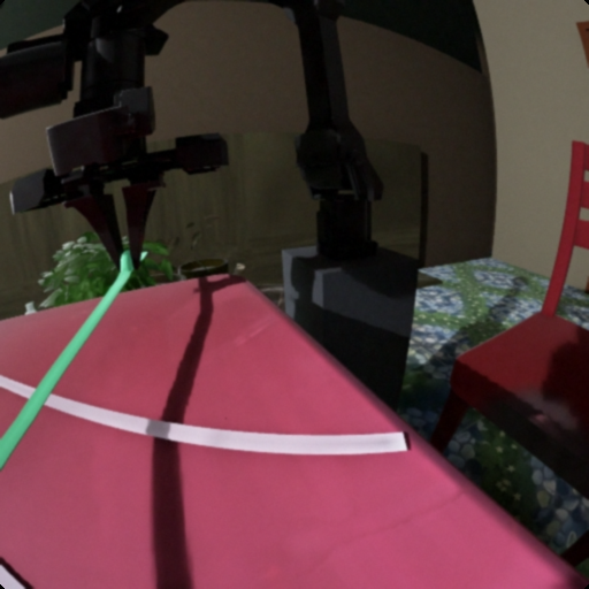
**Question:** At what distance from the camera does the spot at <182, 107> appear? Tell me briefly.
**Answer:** Roughly 113.9 cm.

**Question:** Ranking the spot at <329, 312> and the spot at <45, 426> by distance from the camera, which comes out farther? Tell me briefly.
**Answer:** I think the spot at <329, 312>.

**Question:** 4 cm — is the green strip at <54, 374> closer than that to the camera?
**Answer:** No.

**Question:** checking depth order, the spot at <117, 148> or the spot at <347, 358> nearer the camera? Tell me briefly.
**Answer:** the spot at <117, 148>

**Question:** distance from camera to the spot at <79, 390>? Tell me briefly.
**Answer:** Maybe 11.9 cm.

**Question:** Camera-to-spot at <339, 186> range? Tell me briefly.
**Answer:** Its depth is about 31.9 cm.

